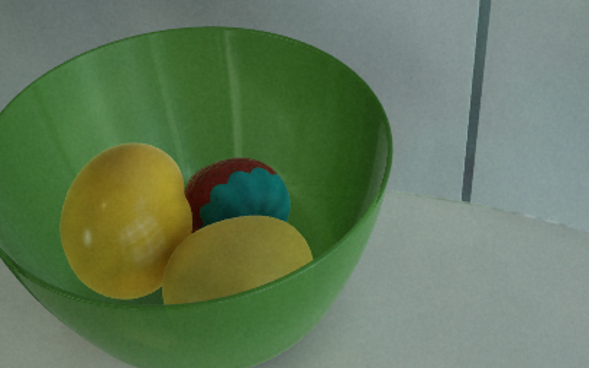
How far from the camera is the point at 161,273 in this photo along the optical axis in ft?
1.151

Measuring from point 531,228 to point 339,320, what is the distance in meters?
0.102

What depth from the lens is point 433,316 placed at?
14.57 inches

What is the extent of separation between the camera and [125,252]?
33.5cm

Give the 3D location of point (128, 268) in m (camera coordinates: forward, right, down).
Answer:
(0.339, -0.063, 0.032)

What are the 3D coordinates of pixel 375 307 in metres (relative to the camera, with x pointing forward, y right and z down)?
(0.375, 0.034, 0.052)

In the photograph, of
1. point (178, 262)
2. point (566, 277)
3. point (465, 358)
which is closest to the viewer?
point (178, 262)

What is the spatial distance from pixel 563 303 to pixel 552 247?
3.2 cm

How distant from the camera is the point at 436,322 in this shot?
1.207ft

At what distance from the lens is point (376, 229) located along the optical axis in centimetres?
40.8

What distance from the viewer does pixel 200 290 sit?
32.3cm

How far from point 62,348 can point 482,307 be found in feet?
0.578

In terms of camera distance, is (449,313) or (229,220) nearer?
(229,220)

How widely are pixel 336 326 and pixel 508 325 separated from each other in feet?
0.233

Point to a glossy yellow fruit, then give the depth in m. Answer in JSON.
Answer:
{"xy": [113, 260], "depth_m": 0.335}

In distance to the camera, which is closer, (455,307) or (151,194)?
(151,194)

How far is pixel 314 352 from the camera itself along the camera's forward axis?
36.0cm

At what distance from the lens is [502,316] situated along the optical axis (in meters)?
0.368
